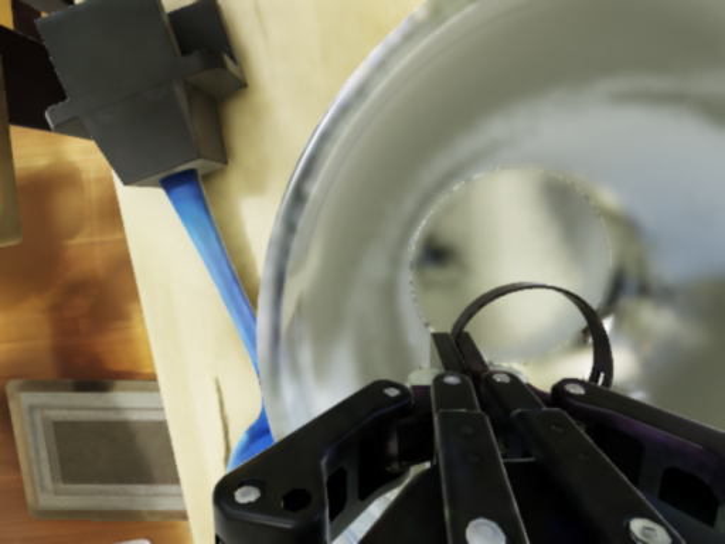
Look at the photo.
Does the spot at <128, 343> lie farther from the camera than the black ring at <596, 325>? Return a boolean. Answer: True
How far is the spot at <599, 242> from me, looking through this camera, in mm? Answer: Somewhere near 263 mm.
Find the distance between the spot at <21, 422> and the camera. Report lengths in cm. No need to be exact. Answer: It's 131 cm away.
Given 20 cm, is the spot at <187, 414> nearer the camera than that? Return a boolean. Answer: False
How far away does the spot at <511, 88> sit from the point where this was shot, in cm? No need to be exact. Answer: That's 21 cm.
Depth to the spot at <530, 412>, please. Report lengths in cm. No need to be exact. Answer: Its depth is about 10 cm.
